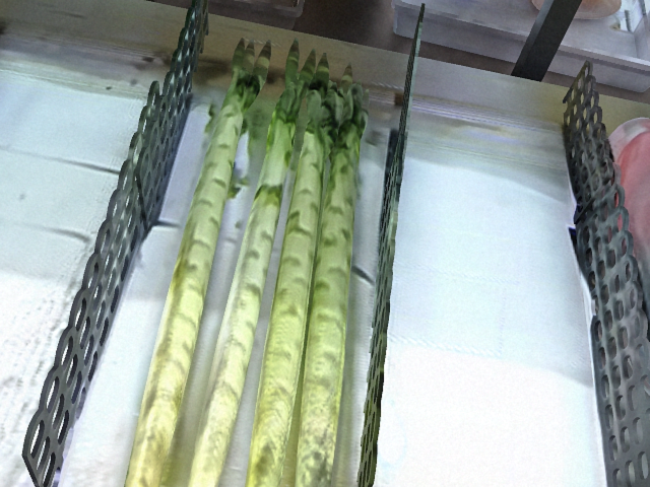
Operator: Please report the distance between the lens and the celtuce stalk @ (185, 303).
A. 0.767 metres B. 0.268 metres C. 0.158 metres D. 0.453 metres
Robot: A.
Operator: Please report the distance between the lens and the black mesh divider @ (151, 168).
A. 0.832 metres B. 0.192 metres C. 0.399 metres
Robot: A.
Operator: Please report the distance between the lens and point (261, 56).
A. 0.560 metres B. 1.002 metres C. 0.175 metres D. 0.313 metres
Robot: B.
